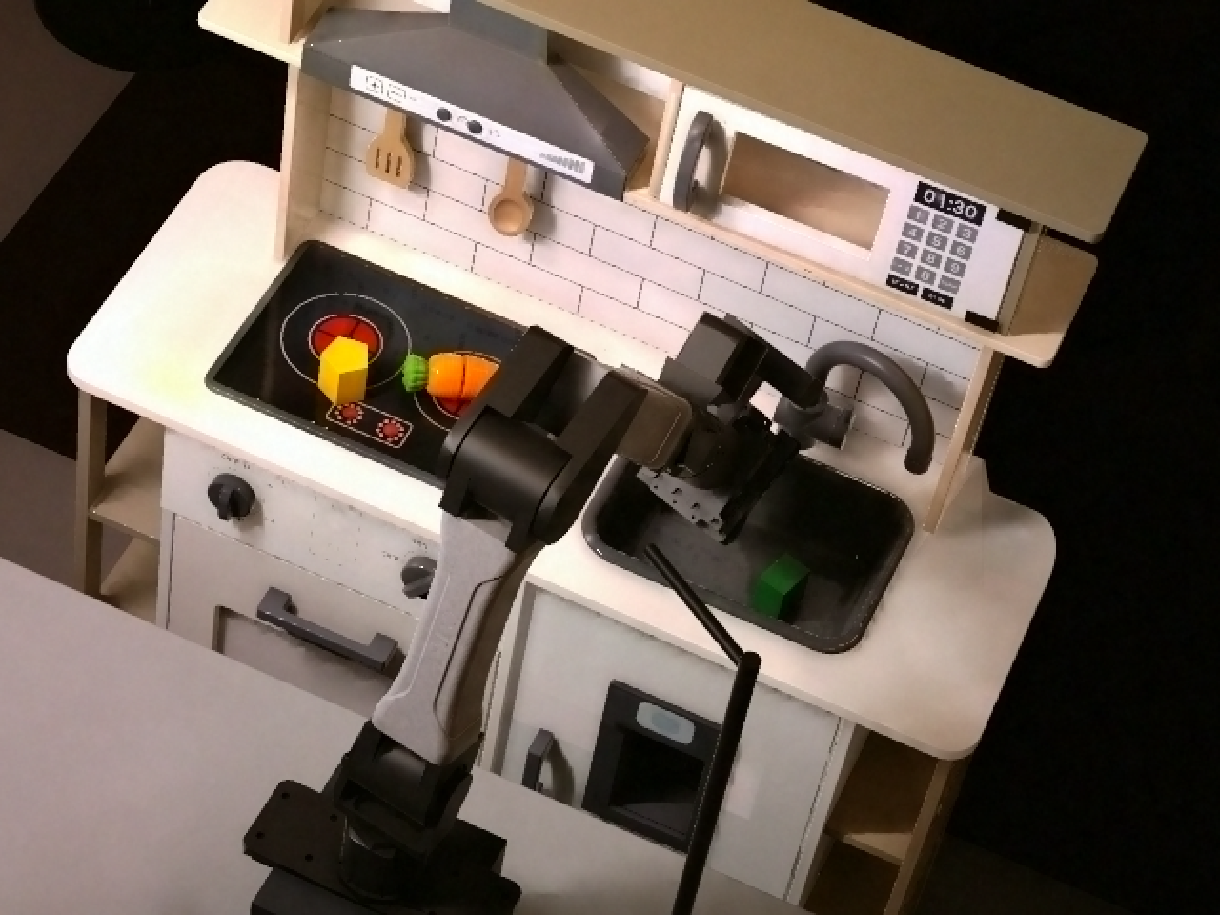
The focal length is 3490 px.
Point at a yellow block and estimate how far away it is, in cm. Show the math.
Position in the image: (349, 365)
Opposite edges: (340, 405), (346, 337)
Size in pixels = sqrt((346 - 340)^2 + (405 - 337)^2) = 68 px
Physical size ≈ 5.6 cm
Distance from the camera = focal length * physical size / size in pixels = 3490 * 5.6 / 68 = 287.4 cm
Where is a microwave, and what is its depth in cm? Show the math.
Position in the image: (936, 258)
Opposite edges: (671, 143), (1010, 274)
Size in pixels = sqrt((1010 - 671)^2 + (274 - 143)^2) = 363 px
Physical size ≈ 27.1 cm
Distance from the camera = focal length * physical size / size in pixels = 3490 * 27.1 / 363 = 260.5 cm
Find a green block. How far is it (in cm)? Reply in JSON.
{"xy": [780, 589], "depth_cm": 280.0}
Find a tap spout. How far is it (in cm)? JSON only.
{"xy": [917, 406], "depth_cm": 275.2}
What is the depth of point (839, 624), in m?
2.829
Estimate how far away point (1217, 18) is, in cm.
338.5
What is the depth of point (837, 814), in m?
2.870
